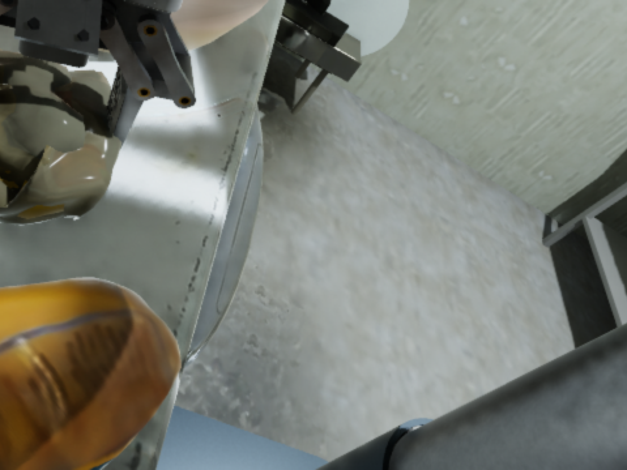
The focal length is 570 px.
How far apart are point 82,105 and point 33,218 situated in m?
0.06

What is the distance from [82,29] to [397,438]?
49.3 cm

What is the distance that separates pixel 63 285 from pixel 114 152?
8.2 cm

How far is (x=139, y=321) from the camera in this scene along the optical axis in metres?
0.25

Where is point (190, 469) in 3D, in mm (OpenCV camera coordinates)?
(-220, 416, 1017)

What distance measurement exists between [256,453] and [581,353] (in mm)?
811

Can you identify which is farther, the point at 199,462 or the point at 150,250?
the point at 199,462

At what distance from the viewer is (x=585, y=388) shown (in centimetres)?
40.5

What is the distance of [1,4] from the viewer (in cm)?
22.1

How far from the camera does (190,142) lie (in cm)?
44.0

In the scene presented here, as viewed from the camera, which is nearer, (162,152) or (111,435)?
(111,435)

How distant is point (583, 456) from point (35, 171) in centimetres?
38.5

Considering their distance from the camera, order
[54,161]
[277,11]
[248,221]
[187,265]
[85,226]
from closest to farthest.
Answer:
[54,161] < [85,226] < [187,265] < [248,221] < [277,11]

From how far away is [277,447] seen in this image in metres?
1.14

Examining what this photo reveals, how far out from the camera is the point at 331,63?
205.6 cm

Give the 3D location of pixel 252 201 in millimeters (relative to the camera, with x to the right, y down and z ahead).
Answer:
(-52, -28, 489)

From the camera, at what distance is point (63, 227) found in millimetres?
339

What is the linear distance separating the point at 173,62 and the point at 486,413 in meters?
0.38

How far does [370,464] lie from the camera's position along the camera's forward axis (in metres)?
0.57

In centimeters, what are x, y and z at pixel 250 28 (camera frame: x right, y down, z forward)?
(-6.5, -21.1, 58.4)

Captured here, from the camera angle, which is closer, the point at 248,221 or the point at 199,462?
the point at 248,221

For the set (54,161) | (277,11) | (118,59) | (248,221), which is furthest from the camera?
(277,11)

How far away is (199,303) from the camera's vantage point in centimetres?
37.1
